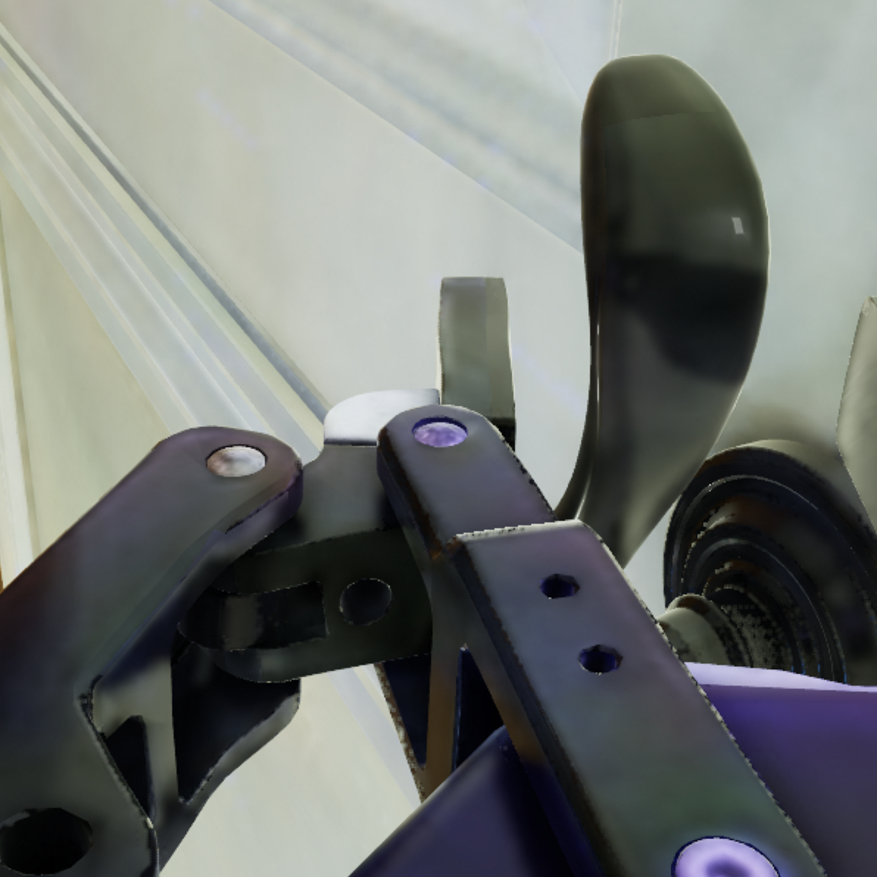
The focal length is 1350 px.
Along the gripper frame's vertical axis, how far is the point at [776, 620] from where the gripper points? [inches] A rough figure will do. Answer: The gripper should go 2 in down.
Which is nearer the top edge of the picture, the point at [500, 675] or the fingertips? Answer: The fingertips are nearer the top of the picture than the point at [500, 675].
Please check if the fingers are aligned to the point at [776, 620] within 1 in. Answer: no
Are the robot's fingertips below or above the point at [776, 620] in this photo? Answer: The robot's fingertips appear above the point at [776, 620] in the photo.
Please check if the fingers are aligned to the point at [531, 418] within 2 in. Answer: no
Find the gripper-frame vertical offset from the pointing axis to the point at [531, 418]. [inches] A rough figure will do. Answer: Shift 3 in down.
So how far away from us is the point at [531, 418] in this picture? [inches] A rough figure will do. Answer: About 12 in from the camera.
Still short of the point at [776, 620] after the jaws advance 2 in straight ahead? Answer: no
